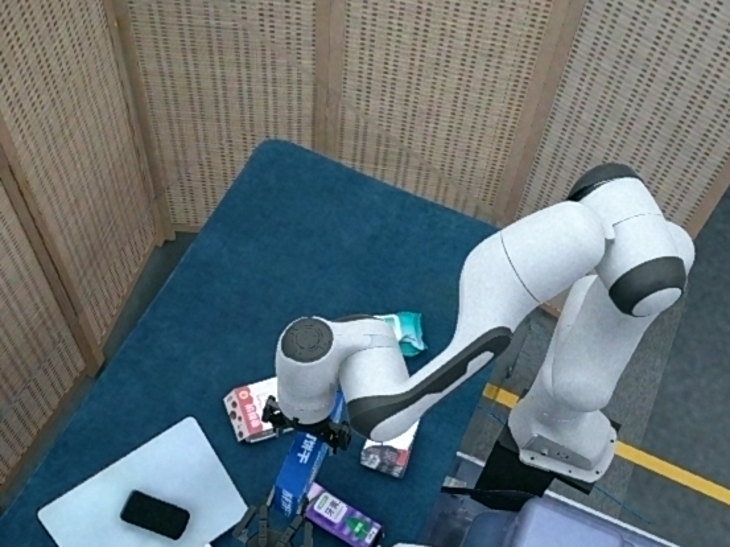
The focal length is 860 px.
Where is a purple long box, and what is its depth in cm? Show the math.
Position in the image: (333, 510)
Edge pixels: (334, 535), (351, 507)
Size in pixels = sqrt((351 - 334)^2 + (535 - 507)^2) = 33 px
Real size ≈ 6.1 cm
Distance = focal length * real size / size in pixels = 860 * 6.1 / 33 = 159.0 cm
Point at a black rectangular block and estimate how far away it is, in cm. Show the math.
Position in the image: (137, 509)
Edge pixels: (124, 503), (186, 527)
Size in pixels = sqrt((186 - 124)^2 + (527 - 503)^2) = 66 px
Real size ≈ 11.3 cm
Distance = focal length * real size / size in pixels = 860 * 11.3 / 66 = 147.2 cm
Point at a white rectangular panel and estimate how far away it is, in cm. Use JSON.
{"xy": [185, 461], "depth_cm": 150.8}
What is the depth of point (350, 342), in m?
1.174
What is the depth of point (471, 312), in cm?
111.6
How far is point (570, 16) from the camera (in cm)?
189.7
